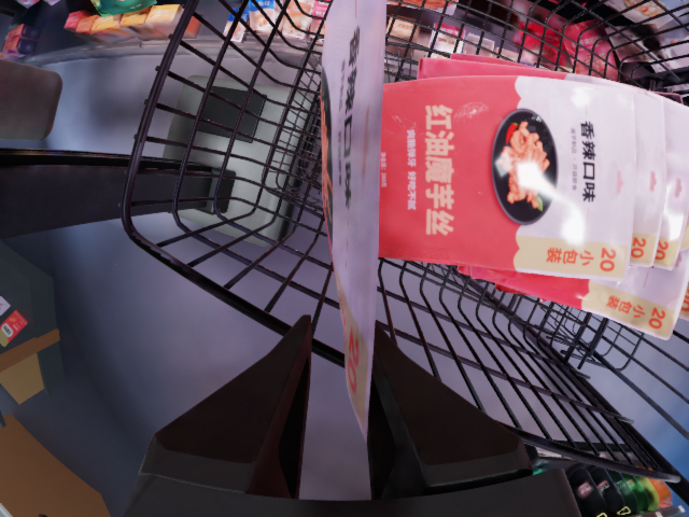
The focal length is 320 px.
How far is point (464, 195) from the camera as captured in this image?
10.49 inches

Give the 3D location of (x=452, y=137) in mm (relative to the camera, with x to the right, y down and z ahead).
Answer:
(95, -107, 261)

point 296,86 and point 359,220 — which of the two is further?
point 296,86

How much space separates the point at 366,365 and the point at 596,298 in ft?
1.05

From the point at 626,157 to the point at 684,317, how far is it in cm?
17.2

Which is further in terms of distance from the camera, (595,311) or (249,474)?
(595,311)

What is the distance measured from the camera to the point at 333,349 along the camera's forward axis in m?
0.16

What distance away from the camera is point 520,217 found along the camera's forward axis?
25.1cm

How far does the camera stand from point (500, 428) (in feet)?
0.15

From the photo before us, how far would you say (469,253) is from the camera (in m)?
0.28

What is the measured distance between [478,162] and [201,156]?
2.863ft

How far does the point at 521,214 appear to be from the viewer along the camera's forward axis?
0.25 meters

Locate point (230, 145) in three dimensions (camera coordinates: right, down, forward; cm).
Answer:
(-10.5, -10.4, 27.5)

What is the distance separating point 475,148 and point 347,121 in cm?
18.3

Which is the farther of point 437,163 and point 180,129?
point 180,129

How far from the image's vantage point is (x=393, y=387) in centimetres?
6.4

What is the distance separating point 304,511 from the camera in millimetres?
34
